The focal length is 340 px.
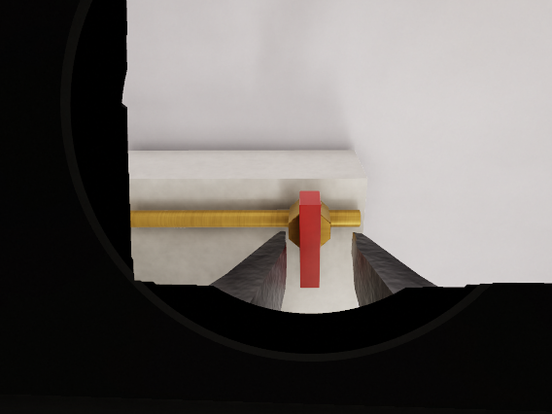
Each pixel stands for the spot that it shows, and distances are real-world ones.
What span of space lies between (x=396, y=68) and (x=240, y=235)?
0.379ft

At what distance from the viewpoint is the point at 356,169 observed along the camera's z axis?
0.516 ft

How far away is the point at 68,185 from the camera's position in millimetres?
16

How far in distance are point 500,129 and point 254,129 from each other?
0.136 metres

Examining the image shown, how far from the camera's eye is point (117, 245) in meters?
0.016

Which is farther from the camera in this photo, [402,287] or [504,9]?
[504,9]

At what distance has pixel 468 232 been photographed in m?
0.205

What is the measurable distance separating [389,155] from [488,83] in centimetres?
6.1

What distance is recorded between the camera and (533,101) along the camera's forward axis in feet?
0.555

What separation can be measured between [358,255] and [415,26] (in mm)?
120

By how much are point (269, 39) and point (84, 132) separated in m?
0.172

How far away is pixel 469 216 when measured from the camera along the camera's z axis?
0.657 feet

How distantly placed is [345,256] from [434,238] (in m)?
0.081

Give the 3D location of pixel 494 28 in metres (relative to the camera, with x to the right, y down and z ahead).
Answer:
(0.106, -0.087, 0.157)

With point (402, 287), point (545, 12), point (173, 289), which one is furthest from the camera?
point (545, 12)

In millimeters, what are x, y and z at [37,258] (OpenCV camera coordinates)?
(-11, 2, 17)

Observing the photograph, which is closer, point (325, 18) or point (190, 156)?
point (325, 18)

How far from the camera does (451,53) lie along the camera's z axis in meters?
0.164

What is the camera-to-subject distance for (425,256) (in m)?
0.215

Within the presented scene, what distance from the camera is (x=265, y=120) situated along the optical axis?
0.610 ft

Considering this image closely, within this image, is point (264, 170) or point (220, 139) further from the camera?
point (220, 139)

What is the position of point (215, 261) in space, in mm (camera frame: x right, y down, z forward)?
(-30, 28, 172)

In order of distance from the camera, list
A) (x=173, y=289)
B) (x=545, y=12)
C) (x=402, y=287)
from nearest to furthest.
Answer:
(x=173, y=289) → (x=402, y=287) → (x=545, y=12)
